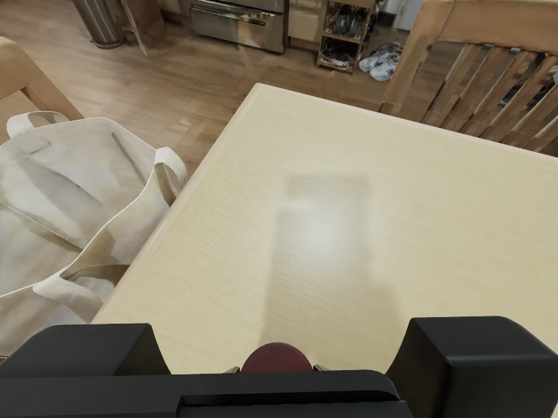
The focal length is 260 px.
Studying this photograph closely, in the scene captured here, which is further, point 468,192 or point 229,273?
point 468,192

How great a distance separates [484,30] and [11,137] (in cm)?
75.1

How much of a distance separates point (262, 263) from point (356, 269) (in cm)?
10.4

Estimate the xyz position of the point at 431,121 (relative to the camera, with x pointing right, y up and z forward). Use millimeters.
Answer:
(358, 205, 616)

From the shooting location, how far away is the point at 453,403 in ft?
0.14

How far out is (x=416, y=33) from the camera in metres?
0.47

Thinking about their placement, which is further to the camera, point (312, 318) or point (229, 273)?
point (229, 273)

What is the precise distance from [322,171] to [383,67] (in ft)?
5.65

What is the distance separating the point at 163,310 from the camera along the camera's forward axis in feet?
0.87

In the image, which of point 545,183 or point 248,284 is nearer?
point 248,284

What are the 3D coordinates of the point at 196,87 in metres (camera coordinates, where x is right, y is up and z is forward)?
(-0.525, 0.775, 1.676)

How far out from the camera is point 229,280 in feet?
0.93

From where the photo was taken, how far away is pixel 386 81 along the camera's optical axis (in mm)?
1746

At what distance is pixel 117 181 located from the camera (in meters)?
0.47

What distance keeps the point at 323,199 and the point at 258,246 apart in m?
0.10

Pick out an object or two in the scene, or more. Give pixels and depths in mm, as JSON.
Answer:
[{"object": "dark shoe", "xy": [337, 56], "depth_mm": 1731}, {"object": "trainer", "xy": [381, 72], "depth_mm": 1718}, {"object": "wooden chair", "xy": [522, 27], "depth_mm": 440}]

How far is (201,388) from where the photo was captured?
0.03 metres

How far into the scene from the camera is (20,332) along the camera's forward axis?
0.28 metres
